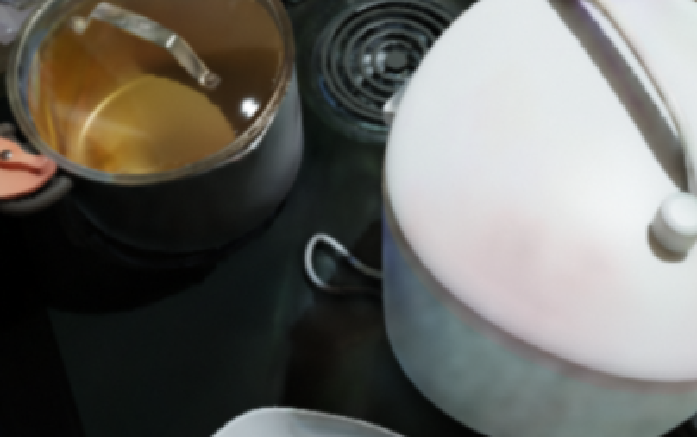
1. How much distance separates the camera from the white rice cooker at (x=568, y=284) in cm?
45.5 cm
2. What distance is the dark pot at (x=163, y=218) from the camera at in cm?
67.3 cm
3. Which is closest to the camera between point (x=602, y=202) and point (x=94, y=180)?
Point (x=602, y=202)
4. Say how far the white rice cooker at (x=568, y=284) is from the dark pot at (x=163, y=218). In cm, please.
34.5 cm
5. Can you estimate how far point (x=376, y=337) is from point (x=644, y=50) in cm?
33.7 cm
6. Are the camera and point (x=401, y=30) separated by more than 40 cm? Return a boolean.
True
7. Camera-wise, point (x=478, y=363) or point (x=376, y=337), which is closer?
Point (x=478, y=363)
